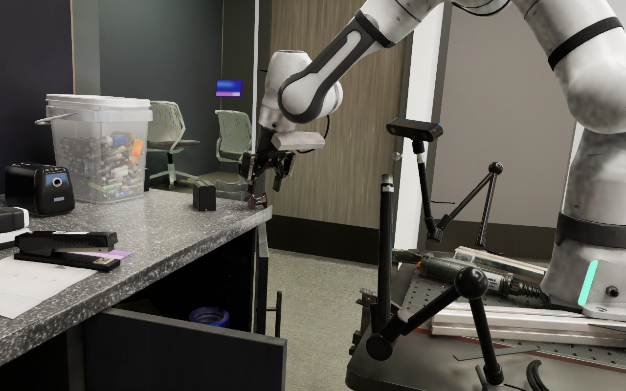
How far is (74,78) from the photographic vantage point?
4.543ft

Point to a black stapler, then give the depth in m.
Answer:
[58, 254], 0.787 m

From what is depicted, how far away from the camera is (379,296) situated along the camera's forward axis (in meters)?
0.62

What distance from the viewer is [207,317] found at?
133.1 cm

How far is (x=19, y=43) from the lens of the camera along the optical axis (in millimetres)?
1211

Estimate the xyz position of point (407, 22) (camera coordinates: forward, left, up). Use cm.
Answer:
(94.3, -18.3, 33.4)

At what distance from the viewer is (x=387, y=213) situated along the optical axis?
2.086 feet

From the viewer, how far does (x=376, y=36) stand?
92.6 centimetres

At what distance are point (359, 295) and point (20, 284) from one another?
2.36 m

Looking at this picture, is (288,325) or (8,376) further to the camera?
(288,325)

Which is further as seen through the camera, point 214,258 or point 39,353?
point 214,258

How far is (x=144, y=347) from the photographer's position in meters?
0.70

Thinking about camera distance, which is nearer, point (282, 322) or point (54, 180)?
point (54, 180)

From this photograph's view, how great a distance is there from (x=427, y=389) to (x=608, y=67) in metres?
0.51

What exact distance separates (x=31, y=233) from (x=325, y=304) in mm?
2103

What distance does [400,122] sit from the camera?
1.19 m

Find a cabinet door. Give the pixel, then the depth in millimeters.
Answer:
(260, 256), 982 millimeters

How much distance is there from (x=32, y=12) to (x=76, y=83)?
0.22m

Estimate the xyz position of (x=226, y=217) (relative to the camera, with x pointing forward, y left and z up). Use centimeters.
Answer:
(113.4, 20.2, -5.1)

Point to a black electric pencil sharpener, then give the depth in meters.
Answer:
(45, 196), 1.025 meters

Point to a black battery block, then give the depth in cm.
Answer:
(200, 190), 115.6 cm
